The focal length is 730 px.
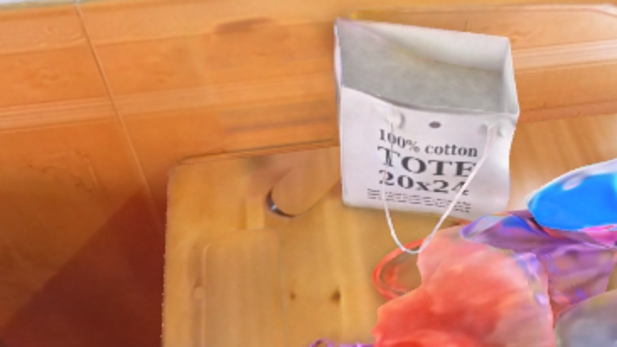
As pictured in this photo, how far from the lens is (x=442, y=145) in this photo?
806mm

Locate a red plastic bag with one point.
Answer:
[472,287]

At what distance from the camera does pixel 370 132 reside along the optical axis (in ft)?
2.749

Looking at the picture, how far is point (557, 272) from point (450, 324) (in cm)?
16.4

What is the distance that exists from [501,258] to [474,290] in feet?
0.200

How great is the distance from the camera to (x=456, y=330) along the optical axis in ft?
2.571

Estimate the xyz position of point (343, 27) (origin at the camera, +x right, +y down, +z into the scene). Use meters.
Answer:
(0.042, -0.174, 0.870)

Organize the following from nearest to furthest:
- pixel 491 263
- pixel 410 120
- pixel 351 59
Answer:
1. pixel 410 120
2. pixel 491 263
3. pixel 351 59

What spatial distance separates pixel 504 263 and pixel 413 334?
147 millimetres

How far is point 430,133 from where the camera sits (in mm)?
791

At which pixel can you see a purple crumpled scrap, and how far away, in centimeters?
(570, 282), 85.2 centimeters

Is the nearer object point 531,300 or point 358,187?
point 531,300

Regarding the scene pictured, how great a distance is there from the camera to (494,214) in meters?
0.866

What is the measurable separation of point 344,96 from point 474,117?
0.144 meters

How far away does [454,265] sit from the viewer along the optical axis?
33.16 inches

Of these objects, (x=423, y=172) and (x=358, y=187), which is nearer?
(x=423, y=172)

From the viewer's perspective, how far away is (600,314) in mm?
808

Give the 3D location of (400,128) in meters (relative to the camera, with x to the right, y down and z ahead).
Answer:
(0.102, -0.049, 0.797)

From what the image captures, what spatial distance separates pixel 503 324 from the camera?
0.789 metres

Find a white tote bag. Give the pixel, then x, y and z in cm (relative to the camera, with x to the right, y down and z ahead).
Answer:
(429, 133), at (13.2, -4.3, 79.1)
